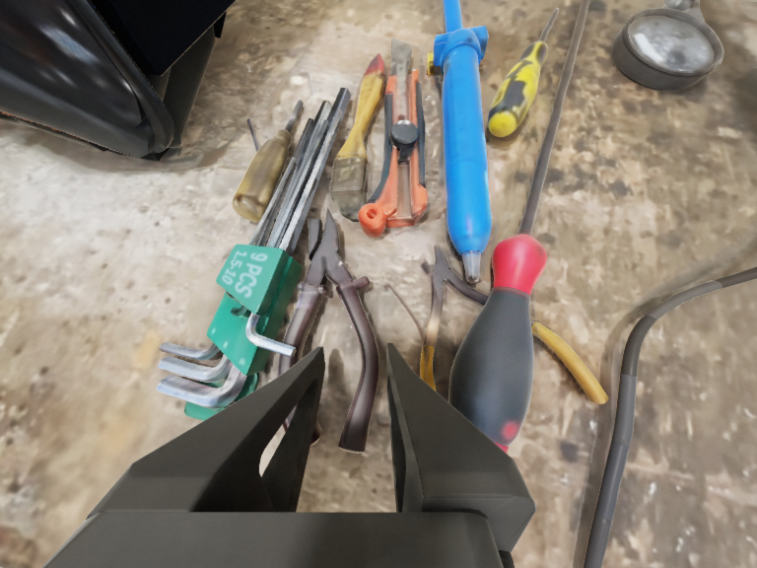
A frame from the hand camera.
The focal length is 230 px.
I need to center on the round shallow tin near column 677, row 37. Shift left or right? right
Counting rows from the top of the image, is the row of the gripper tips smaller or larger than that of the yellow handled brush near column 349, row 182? larger
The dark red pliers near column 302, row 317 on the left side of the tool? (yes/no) yes
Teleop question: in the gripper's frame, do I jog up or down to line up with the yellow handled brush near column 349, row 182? up
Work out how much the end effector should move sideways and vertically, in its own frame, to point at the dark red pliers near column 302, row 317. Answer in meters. left: 0.030 meters, up: 0.014 meters
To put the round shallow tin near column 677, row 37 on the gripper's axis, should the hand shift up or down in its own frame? up
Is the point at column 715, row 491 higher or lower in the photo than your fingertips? lower
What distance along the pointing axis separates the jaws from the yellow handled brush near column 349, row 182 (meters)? 0.075 meters
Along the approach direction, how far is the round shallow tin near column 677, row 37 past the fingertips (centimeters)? 16.3 centimeters
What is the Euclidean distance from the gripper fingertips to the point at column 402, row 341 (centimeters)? 3.2 centimeters
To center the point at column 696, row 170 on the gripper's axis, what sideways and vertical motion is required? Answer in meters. right: 0.241 meters, up: 0.089 meters
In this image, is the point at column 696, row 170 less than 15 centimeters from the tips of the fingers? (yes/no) no
